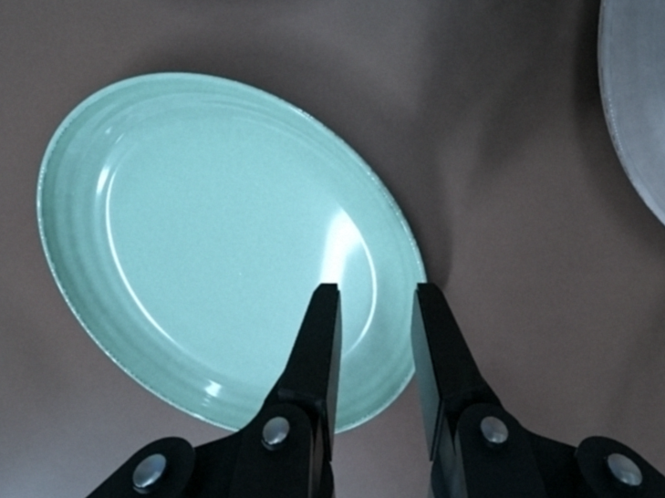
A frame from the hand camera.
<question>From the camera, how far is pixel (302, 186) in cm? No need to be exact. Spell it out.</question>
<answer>fifteen centimetres</answer>
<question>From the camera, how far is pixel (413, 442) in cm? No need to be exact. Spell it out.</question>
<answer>twenty-two centimetres</answer>
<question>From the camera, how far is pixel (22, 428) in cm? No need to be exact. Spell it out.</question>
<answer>thirty-six centimetres</answer>
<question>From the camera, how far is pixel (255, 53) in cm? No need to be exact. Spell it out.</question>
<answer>fourteen centimetres</answer>
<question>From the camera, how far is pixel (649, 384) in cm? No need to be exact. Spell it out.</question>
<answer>fifteen centimetres</answer>
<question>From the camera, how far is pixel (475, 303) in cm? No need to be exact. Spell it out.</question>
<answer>sixteen centimetres</answer>
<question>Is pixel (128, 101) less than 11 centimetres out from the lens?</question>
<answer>no</answer>
